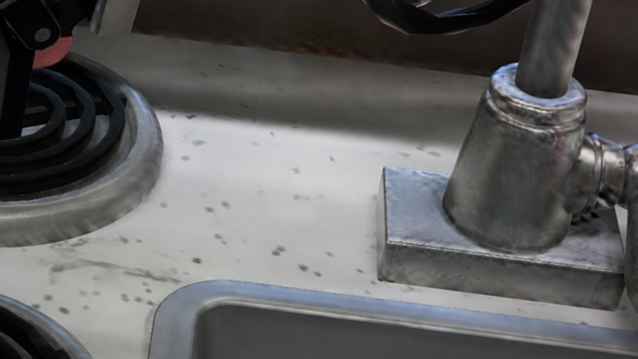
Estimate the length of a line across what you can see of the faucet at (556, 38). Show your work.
True span ≈ 1.9 cm
Edge pixels: (527, 30), (580, 45)
Apparent span = √((580 - 527)² + (45 - 30)²) = 55 px
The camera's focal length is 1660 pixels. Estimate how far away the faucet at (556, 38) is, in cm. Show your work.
Depth = focal length × true span / apparent span = 1660 × 1.9 / 55 = 57.3 cm
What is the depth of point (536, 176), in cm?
58.6
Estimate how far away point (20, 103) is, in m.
0.46
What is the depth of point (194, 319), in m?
0.58
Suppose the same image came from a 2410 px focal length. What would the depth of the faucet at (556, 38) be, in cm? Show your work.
Depth = focal length × true span / apparent span = 2410 × 1.9 / 55 = 83.3 cm
